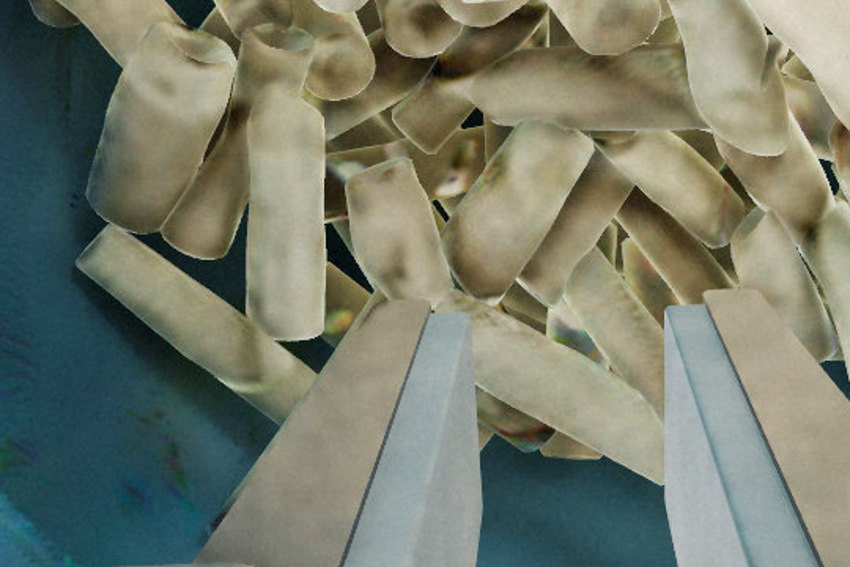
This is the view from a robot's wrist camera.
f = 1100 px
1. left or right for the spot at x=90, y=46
Left.
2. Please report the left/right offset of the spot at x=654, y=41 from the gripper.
0.016 m right.
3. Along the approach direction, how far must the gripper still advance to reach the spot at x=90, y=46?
0.106 m.
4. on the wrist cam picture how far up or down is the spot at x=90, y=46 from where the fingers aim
0.020 m up.
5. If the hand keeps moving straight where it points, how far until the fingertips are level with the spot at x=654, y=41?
0.116 m.
